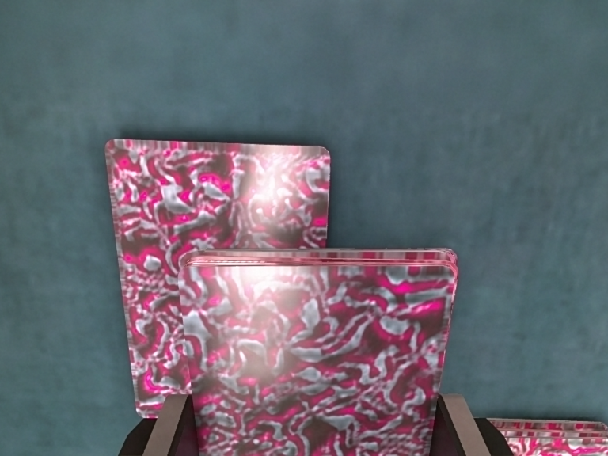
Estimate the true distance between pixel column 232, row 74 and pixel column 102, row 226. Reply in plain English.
My estimate is 5.8 centimeters.
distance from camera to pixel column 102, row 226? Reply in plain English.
The camera is 12.6 centimeters from pixel column 102, row 226.
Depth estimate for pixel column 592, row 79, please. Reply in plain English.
I'd estimate 11.0 centimeters.
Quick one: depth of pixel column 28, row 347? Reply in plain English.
About 14.1 centimeters.
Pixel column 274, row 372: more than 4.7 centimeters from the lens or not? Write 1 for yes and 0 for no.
1
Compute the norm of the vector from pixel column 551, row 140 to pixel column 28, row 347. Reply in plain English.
Looks like 16.9 centimeters.
